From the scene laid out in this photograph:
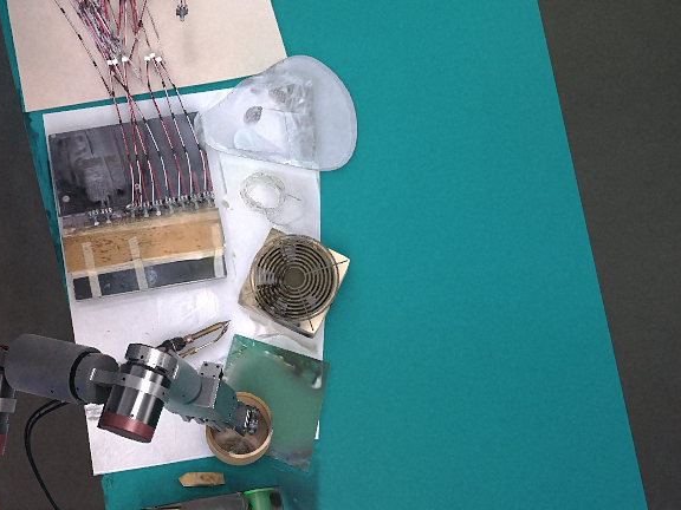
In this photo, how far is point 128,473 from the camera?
442.4cm

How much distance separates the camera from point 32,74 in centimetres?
453.9

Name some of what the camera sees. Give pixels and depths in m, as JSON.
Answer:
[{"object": "translucent plastic bag", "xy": [309, 108], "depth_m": 4.535}, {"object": "green spool", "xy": [261, 503], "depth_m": 4.318}, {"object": "jig board", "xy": [91, 260], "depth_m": 4.475}, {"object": "fume extractor fan", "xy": [296, 273], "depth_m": 4.467}]

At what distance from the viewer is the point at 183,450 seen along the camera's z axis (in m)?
4.44

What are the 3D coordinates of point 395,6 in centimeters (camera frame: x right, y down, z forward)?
(7.6, -34.4, 459.4)

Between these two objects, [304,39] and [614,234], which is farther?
[614,234]

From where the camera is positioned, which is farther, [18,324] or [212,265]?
[18,324]

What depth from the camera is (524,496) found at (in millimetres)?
4448

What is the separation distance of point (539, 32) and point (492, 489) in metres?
0.64

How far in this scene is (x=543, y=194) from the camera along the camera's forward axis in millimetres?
4545

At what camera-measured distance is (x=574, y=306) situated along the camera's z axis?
4.51 meters

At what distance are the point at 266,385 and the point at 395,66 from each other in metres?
0.48

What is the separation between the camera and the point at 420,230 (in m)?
4.52

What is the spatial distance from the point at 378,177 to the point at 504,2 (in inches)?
12.08

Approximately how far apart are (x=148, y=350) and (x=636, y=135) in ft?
5.22

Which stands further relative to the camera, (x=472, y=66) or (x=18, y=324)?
(x=18, y=324)

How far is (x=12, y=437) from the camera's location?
5.21m

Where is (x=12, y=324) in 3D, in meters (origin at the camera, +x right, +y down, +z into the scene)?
(-0.518, 0.109, 5.250)
